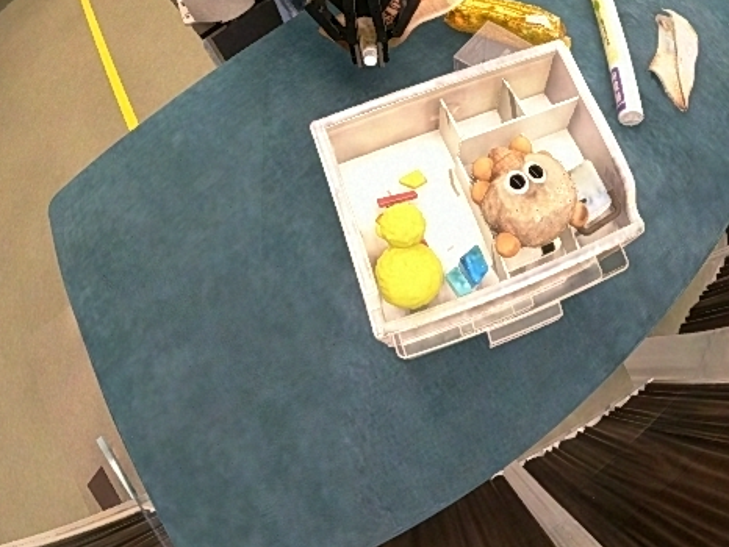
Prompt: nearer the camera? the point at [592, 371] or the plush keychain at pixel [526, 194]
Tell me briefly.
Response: The plush keychain at pixel [526, 194].

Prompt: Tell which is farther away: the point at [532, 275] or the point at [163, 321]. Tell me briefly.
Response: I'd go with the point at [163, 321].

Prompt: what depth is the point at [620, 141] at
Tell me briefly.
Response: Maybe 19.9 in.

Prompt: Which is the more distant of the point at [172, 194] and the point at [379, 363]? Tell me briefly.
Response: The farther one is the point at [172, 194].

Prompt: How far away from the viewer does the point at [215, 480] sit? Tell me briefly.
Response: It's roughly 18.3 in from the lens.

